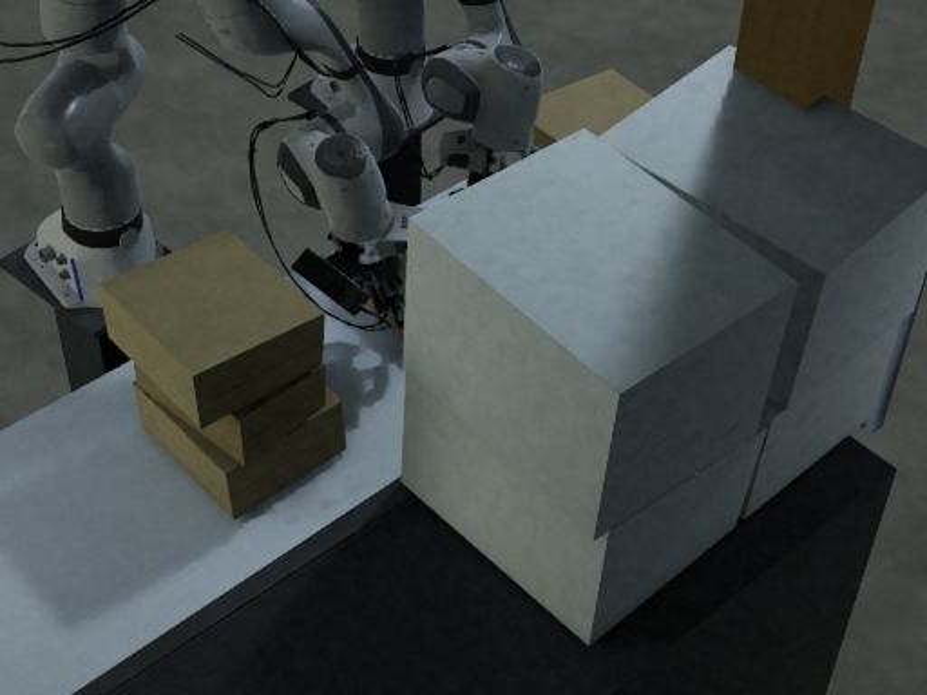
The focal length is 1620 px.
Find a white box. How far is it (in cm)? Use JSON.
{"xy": [621, 332], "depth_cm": 178.1}
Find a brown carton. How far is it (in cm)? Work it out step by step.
Location: (163, 321)
Edge pixels: (136, 364), (289, 282)
Apparent span = √((289 − 136)² + (364 − 282)²) = 174 px
True span ≈ 22.5 cm
Distance = focal length × true span / apparent span = 1620 × 22.5 / 174 = 209.5 cm
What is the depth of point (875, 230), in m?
1.967
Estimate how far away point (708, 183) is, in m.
2.029
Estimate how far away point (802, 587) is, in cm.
227.2
